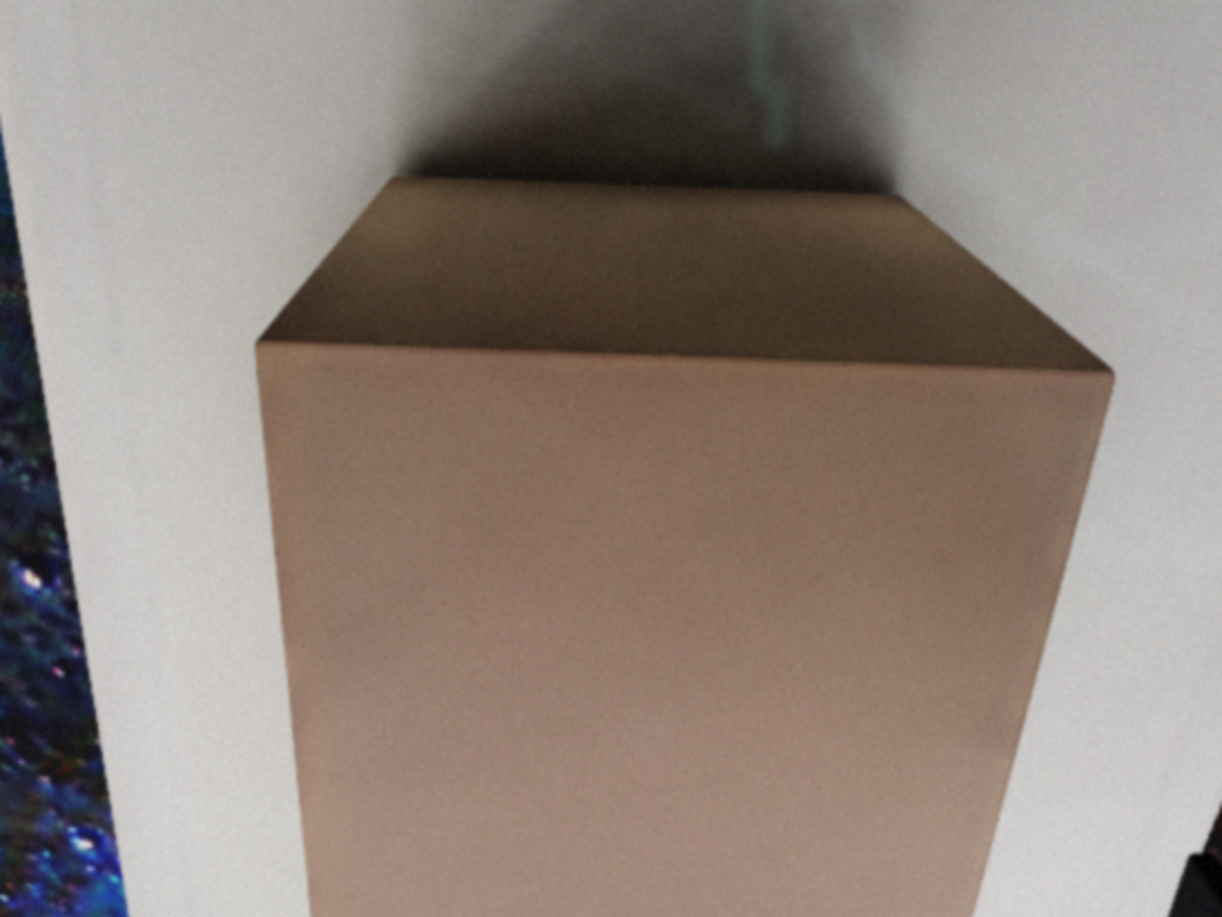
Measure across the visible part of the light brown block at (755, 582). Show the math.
Real size ≈ 5.8 cm
Edges: (276, 567), (1058, 592)
Size in the image = √((1058 - 276)² + (592 - 567)²) = 782 px
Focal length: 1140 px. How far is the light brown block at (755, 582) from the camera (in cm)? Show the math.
Depth = focal length · real size / size in the image = 1140 · 5.8 / 782 = 8.5 cm
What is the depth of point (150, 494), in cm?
14.8
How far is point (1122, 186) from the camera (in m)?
0.13
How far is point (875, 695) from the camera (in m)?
0.09
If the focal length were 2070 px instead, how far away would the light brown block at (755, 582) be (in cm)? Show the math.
Depth = focal length · real size / size in the image = 2070 · 5.8 / 782 = 15.4 cm
